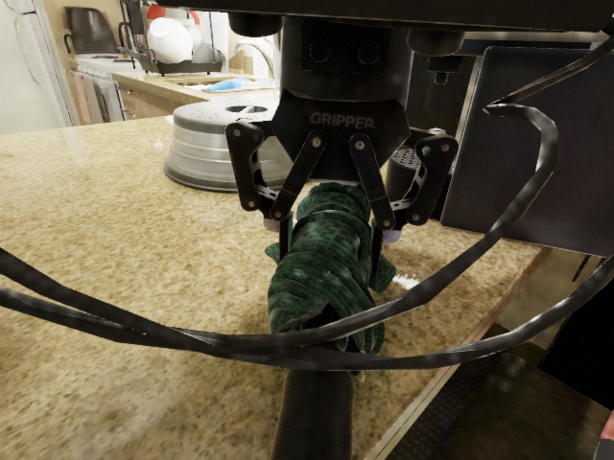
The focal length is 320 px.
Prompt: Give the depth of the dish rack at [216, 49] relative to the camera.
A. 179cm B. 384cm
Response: A. 179cm

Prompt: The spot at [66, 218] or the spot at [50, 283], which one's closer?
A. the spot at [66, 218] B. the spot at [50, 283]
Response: B. the spot at [50, 283]

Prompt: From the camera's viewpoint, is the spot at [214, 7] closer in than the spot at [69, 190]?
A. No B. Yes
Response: B. Yes

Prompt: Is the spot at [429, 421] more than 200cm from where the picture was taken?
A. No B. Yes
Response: A. No

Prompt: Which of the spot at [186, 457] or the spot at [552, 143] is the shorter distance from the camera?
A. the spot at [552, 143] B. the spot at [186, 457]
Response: A. the spot at [552, 143]

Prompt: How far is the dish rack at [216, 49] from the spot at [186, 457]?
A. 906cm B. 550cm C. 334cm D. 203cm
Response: D. 203cm

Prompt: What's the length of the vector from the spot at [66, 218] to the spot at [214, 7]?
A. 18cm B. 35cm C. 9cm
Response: B. 35cm

